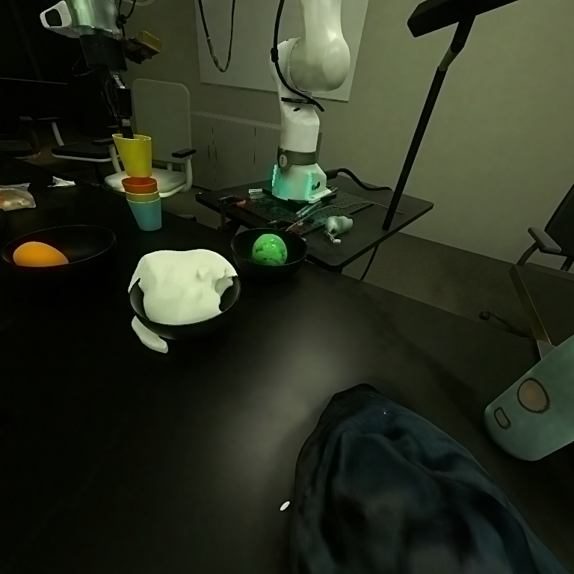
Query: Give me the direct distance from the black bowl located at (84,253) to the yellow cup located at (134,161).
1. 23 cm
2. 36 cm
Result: 1
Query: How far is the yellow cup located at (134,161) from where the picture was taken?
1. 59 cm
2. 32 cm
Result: 1
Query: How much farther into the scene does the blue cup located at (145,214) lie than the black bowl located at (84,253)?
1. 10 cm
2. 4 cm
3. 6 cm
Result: 1
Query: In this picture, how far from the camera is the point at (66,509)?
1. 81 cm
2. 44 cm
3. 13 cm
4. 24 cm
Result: 4
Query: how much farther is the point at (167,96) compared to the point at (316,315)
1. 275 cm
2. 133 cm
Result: 2
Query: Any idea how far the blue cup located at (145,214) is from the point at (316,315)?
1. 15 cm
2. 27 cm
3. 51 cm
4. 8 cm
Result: 3
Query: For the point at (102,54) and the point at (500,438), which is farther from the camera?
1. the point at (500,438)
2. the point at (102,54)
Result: 2
